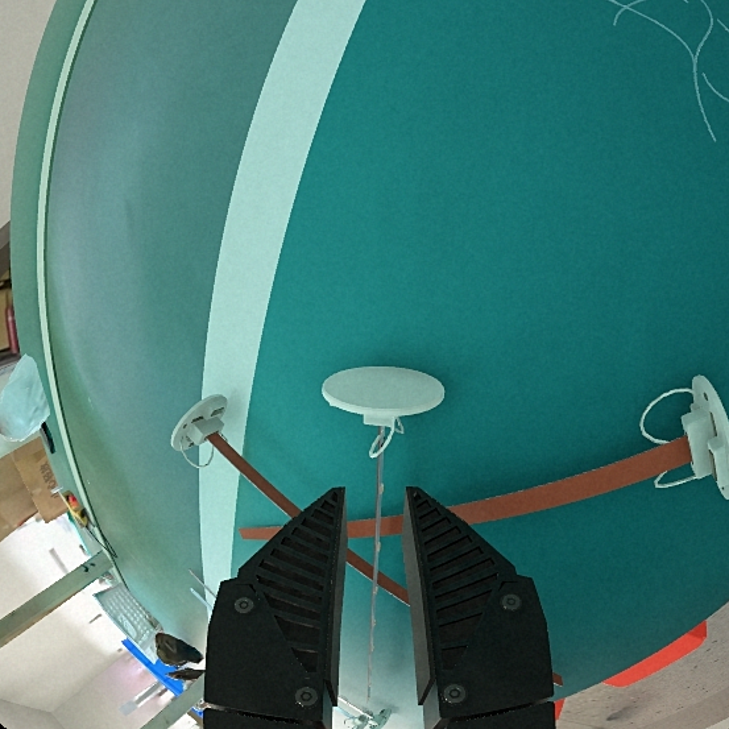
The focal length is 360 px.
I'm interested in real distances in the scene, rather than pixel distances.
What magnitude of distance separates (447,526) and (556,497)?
4.6cm

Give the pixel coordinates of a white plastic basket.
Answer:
(119, 612)

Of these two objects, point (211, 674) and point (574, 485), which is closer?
point (211, 674)

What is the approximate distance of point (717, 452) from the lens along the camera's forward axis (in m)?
0.06

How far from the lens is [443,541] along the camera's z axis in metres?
0.09

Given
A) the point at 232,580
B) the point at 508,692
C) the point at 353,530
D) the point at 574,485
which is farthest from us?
the point at 353,530

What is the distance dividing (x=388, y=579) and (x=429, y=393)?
0.12 m

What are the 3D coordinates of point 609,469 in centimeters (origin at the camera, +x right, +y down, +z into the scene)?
(8.1, 3.6, 9.6)

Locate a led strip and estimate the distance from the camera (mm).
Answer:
(380, 401), 108 mm

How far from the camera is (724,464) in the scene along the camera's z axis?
60 millimetres

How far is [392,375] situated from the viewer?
13.2 cm

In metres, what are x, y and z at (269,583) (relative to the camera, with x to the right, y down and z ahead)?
(-0.024, 0.055, 0.077)

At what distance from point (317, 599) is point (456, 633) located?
0.03m

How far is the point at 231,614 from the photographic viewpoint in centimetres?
6.6

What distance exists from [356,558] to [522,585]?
117 millimetres

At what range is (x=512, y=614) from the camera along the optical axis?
6.5cm

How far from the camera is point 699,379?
0.07m

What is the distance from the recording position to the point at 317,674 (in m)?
0.05
